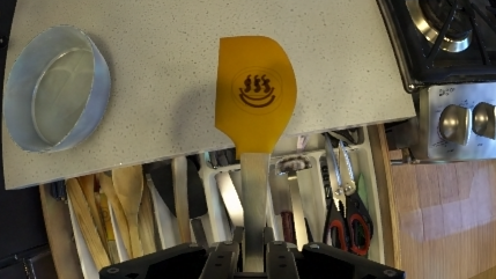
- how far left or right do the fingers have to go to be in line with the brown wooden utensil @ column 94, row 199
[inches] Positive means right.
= -11.7
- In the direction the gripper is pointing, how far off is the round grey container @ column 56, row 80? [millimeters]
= 159
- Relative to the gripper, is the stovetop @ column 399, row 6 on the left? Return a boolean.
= false
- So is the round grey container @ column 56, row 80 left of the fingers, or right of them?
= left
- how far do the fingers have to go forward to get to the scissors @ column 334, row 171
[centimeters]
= 26.2
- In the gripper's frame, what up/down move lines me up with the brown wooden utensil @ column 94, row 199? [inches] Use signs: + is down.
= 1.1
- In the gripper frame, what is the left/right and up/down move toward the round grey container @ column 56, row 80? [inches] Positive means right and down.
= -12.2, -6.8
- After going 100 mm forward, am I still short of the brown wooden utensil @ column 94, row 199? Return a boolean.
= true
